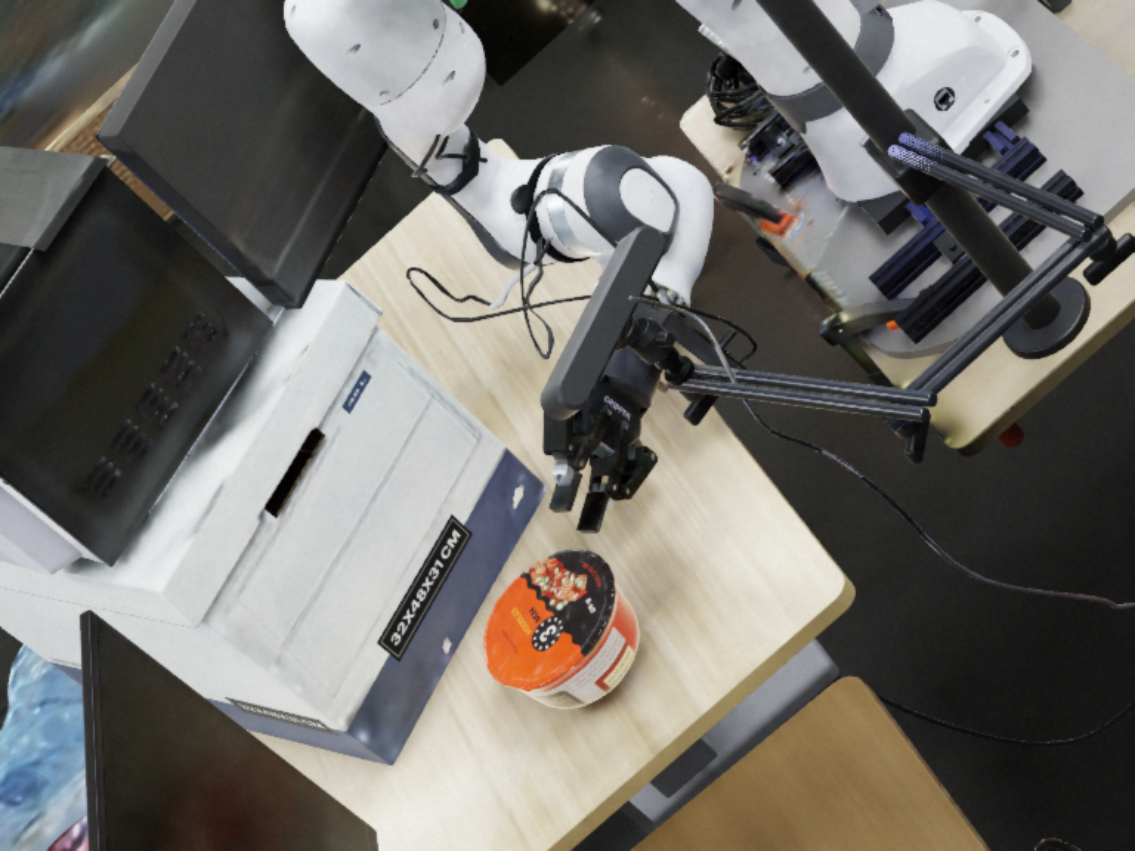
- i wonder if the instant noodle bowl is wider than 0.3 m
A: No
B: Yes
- A
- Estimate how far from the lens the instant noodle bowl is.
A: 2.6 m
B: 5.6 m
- A
